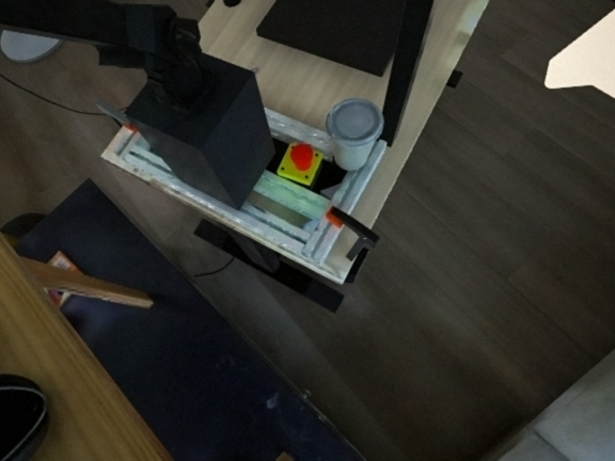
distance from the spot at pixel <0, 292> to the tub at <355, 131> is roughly 0.54 meters
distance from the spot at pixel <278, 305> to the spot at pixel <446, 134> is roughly 0.96 meters
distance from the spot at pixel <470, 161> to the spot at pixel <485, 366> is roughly 0.75 meters
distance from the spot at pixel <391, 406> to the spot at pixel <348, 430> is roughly 0.16 meters
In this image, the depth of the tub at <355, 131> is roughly 0.58 meters.
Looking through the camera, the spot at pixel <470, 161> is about 1.48 meters away.
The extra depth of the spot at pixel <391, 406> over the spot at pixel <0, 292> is 0.79 meters.
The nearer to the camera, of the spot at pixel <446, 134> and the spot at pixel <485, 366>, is the spot at pixel <485, 366>.
